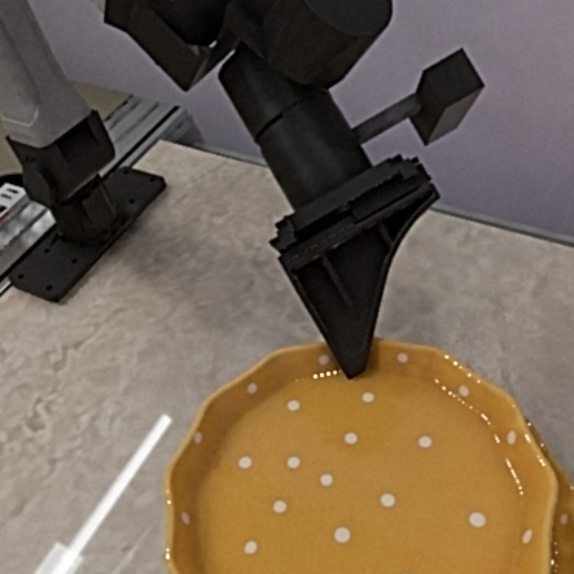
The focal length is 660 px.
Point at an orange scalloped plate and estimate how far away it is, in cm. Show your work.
Pixel: (378, 503)
Edges: (167, 516), (553, 516)
Size in pixels = 553 - 167 = 386 px
Real size: about 18.7 cm
Depth = focal length * real size / size in pixels = 660 * 18.7 / 386 = 32.0 cm
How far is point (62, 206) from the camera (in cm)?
66.6
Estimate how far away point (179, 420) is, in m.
0.57
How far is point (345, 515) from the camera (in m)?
0.34
